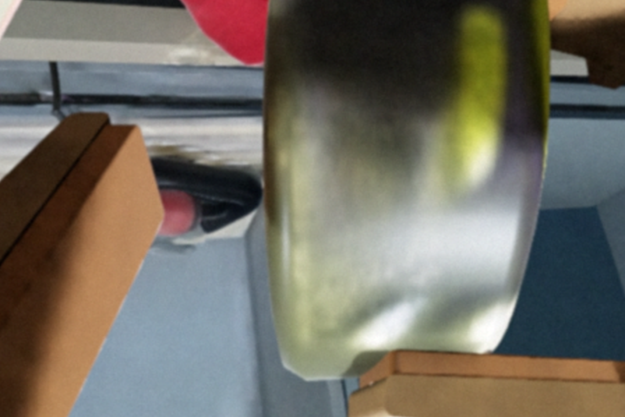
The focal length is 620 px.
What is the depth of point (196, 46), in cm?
74.1
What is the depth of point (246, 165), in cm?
98.1
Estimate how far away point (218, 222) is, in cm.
100.1
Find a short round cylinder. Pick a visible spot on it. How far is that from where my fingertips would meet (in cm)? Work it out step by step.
Where the fingertips would meet: pixel (401, 167), depth ≈ 6.7 cm
Short round cylinder: pixel (374, 244), depth ≈ 6.1 cm
Forward = object depth - fingertip depth = 6.1 - 6.7 = -0.6 cm
Right of the fingertips ≈ -0.3 cm
Down from the fingertips ≈ 0.7 cm
Distance = sqrt(forward^2 + right^2 + down^2) = sqrt((-0.6)^2 + (-0.3)^2 + 0.7^2) = 1.0 cm
